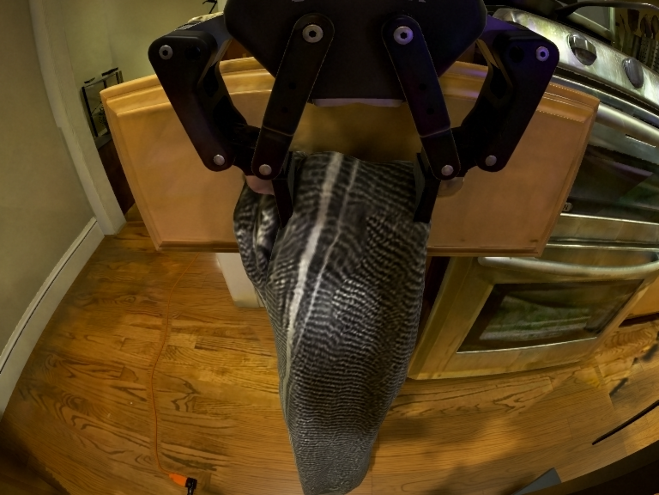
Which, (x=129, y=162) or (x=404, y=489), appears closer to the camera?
(x=129, y=162)

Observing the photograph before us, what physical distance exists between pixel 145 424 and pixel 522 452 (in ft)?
3.837

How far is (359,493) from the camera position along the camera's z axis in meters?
0.626

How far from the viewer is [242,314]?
3.576 feet

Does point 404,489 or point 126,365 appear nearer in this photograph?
point 404,489

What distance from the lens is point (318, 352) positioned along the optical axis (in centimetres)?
17.9

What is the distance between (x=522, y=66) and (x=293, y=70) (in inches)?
2.95

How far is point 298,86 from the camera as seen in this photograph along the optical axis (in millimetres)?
86

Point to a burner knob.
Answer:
(635, 81)

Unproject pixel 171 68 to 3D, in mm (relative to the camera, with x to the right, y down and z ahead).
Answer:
(-53, -60, 82)

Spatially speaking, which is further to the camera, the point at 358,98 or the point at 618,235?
the point at 618,235

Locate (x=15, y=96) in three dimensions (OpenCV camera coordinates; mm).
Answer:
(-1434, -687, 746)

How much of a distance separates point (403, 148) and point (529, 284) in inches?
22.31

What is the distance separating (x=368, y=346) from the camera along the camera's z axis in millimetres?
185

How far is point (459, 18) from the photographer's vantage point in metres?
0.069

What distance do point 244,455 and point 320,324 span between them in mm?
800

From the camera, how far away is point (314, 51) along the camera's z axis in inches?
3.02

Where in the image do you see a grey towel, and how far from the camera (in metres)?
(355, 325), 0.175 metres

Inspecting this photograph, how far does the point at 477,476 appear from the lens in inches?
24.51
